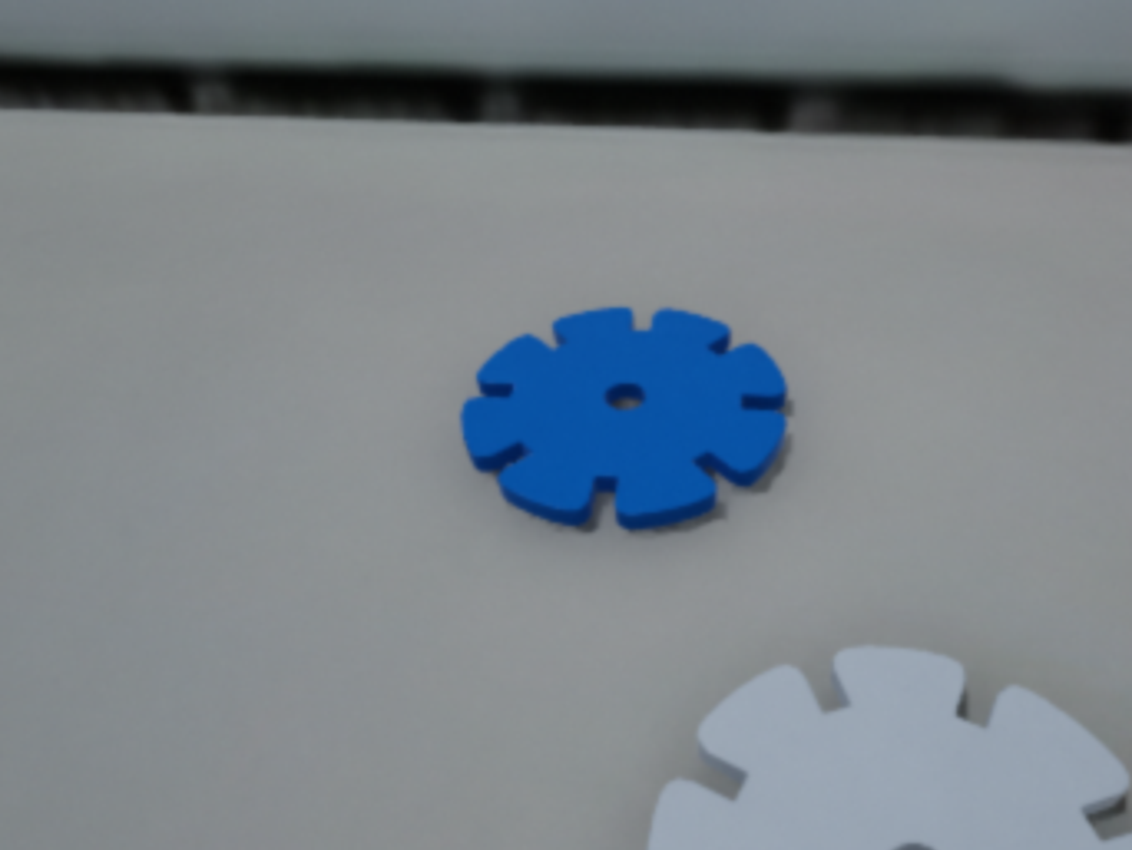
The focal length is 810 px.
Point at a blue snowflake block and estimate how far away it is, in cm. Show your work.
Pixel: (700, 425)
Edge pixels: (460, 418), (783, 418)
Apparent size = 783 - 460 = 323 px
Physical size: about 3.2 cm
Distance from the camera = focal length * physical size / apparent size = 810 * 3.2 / 323 = 8.0 cm
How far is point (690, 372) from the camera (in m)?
0.086
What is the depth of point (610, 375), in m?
0.086
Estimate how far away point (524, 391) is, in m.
0.084
